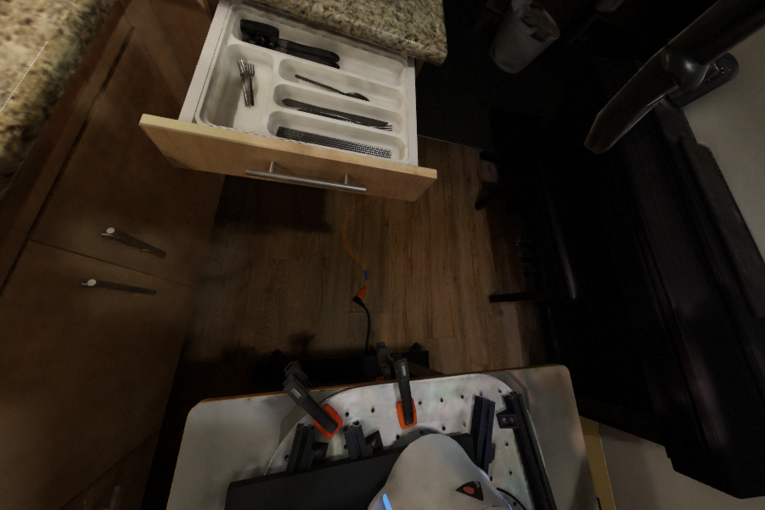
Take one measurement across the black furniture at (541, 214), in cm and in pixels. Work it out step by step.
True size ≈ 57.5 cm
Edges: (534, 164), (554, 299)
Size in the image = √((554 − 534)² + (299 − 164)²) = 136 px
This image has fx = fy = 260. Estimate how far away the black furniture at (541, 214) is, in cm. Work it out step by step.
Distance = focal length × true size ÷ size in the image = 260 × 57.5 ÷ 136 = 109.9 cm
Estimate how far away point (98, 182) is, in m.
0.44
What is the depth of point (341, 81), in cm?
58.0
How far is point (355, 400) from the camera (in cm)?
40.5
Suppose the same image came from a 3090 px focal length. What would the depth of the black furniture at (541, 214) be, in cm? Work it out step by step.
Distance = focal length × true size ÷ size in the image = 3090 × 57.5 ÷ 136 = 1306.4 cm
